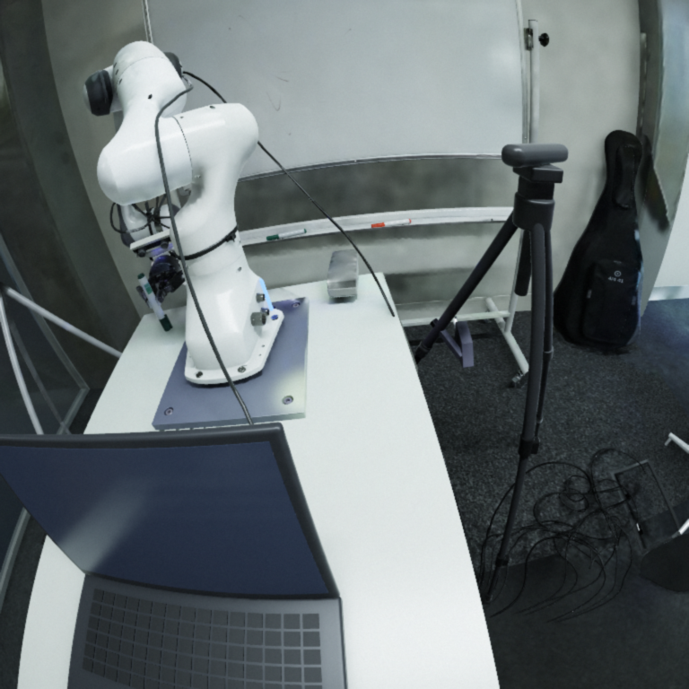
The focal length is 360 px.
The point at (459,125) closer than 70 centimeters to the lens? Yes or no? No
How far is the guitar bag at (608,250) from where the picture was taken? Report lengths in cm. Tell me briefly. Looks like 125.2 centimeters.
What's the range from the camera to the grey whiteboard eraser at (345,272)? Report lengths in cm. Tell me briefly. About 68.7 centimeters.
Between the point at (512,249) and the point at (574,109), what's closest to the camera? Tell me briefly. The point at (574,109) is closer.
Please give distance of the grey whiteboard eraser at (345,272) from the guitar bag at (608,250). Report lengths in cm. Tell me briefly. approx 134.2 centimeters
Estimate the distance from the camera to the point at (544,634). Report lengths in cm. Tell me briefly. Looks like 65.6 centimeters.
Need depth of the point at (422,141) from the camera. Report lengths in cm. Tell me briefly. I'd estimate 97.3 centimeters.
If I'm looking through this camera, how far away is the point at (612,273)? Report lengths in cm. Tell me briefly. It's 126.6 centimeters away.
